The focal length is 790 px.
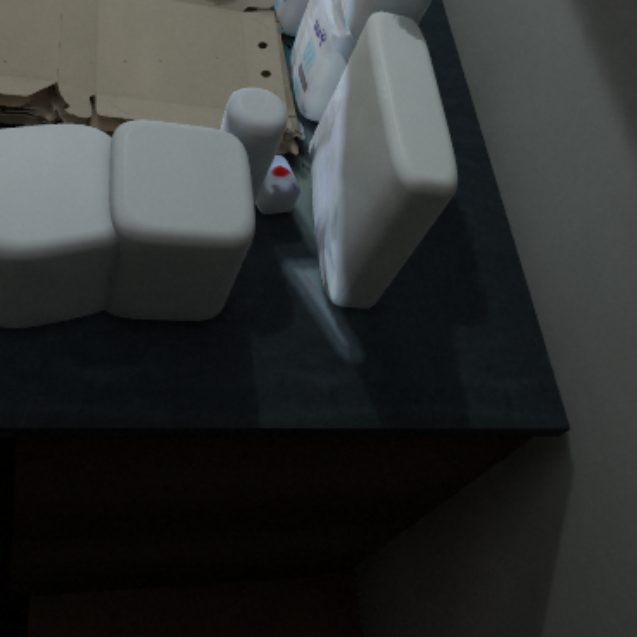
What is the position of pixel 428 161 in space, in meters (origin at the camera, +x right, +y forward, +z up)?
(0.135, 0.952, 0.193)

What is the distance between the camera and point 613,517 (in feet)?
3.71

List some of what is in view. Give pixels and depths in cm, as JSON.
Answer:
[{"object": "plain white pack", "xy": [404, 190], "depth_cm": 94.1}]

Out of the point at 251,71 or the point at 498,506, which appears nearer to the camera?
the point at 251,71

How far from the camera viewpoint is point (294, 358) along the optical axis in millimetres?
1108

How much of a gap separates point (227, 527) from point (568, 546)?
62.3 centimetres

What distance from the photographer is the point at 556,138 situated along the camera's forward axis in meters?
1.29

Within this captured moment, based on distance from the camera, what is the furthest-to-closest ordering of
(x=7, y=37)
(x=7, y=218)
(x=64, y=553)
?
(x=64, y=553) > (x=7, y=37) > (x=7, y=218)

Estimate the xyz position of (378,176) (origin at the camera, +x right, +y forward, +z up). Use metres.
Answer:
(0.077, 0.988, 0.179)

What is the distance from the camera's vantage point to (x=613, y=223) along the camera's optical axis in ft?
3.78

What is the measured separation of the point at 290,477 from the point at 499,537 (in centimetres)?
40.5

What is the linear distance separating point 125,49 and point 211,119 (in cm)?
18.7

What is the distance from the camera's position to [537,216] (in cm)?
133.7

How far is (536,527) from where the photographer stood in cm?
130.6

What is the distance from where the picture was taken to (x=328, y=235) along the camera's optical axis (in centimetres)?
115.3

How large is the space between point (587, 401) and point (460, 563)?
0.50m

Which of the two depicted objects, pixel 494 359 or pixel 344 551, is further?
pixel 344 551

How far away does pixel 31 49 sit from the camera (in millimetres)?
1170
